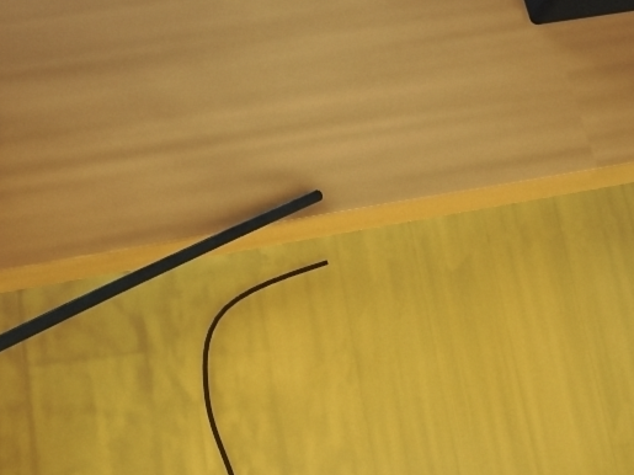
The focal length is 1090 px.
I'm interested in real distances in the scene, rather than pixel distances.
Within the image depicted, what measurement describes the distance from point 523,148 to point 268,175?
0.388 ft

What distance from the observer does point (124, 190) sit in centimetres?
46.3

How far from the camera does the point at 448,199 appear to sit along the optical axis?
49.7 centimetres

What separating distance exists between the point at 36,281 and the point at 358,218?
14.5 centimetres

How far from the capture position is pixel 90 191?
0.46m

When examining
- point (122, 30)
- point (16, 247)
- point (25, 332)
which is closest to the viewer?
point (25, 332)

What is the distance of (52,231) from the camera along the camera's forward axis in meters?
0.45

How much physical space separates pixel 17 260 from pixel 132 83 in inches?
3.71

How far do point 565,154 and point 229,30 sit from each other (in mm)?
163

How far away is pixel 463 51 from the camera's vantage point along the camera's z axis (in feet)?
1.69

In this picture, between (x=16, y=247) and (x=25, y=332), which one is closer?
(x=25, y=332)

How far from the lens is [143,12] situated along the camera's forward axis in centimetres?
49.1

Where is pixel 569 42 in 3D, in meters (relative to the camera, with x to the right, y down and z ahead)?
(0.119, -0.092, 0.525)

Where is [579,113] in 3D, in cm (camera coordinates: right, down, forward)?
(12.1, -5.7, 51.4)

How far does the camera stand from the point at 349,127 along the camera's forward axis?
491 mm

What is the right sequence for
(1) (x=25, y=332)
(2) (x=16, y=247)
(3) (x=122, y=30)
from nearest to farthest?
(1) (x=25, y=332) → (2) (x=16, y=247) → (3) (x=122, y=30)

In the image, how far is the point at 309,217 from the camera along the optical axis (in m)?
0.47

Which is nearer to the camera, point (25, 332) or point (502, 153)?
point (25, 332)

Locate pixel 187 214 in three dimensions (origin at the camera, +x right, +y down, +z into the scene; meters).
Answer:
(-0.055, -0.010, 0.465)

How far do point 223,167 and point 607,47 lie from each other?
19.5cm

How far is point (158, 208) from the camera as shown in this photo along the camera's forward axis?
46.3cm

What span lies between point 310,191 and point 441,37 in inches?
3.97
